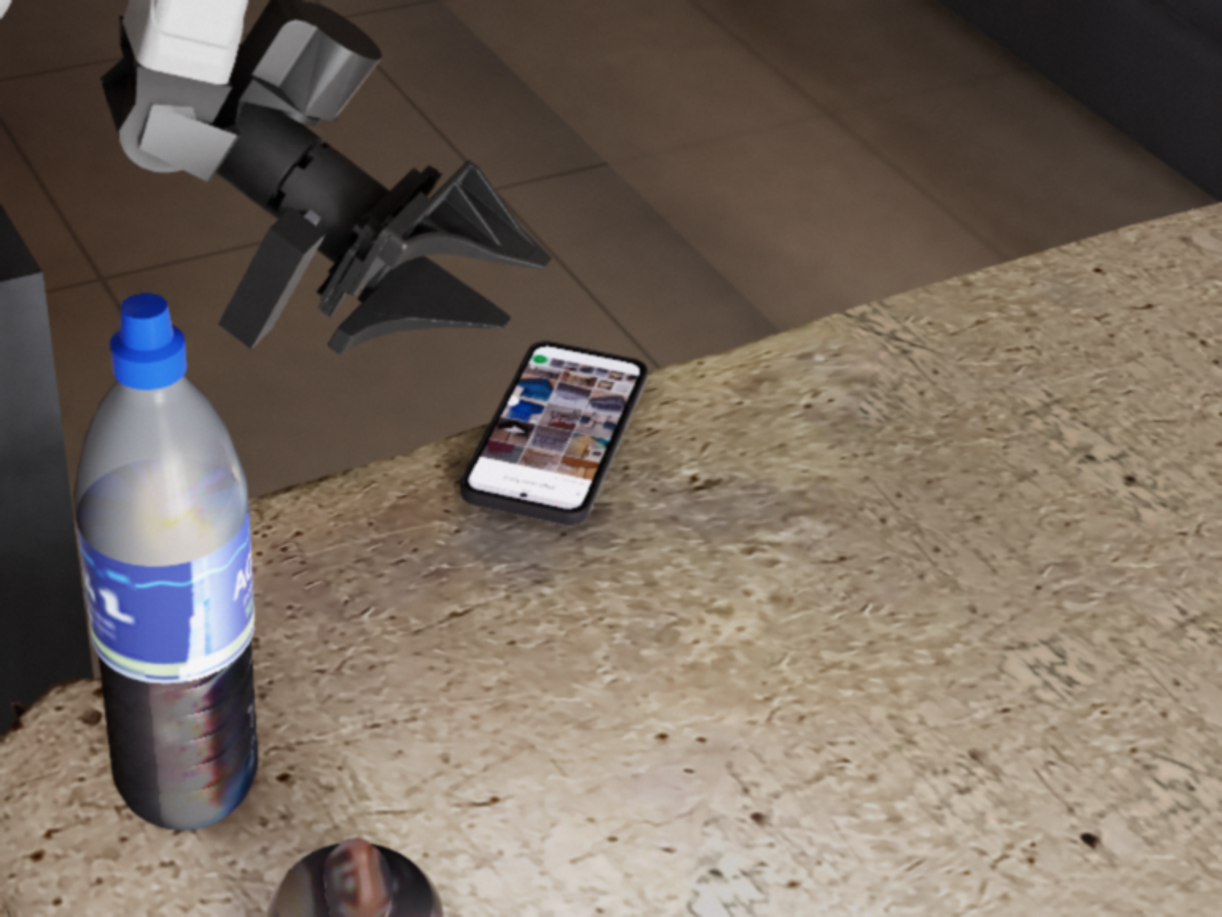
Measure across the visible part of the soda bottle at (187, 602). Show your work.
Physical size ≈ 7.4 cm
Opposite edges: (87, 610), (252, 598)
Size in pixels = sqrt((252 - 87)^2 + (610 - 598)^2) = 165 px
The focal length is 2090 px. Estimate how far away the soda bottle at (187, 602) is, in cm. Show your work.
Distance from the camera = focal length * physical size / size in pixels = 2090 * 7.4 / 165 = 93.7 cm
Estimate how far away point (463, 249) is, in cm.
127.1
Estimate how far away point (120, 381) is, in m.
0.880
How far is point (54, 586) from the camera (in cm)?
137.0
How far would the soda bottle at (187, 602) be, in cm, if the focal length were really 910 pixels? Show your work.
Distance from the camera = focal length * physical size / size in pixels = 910 * 7.4 / 165 = 40.8 cm
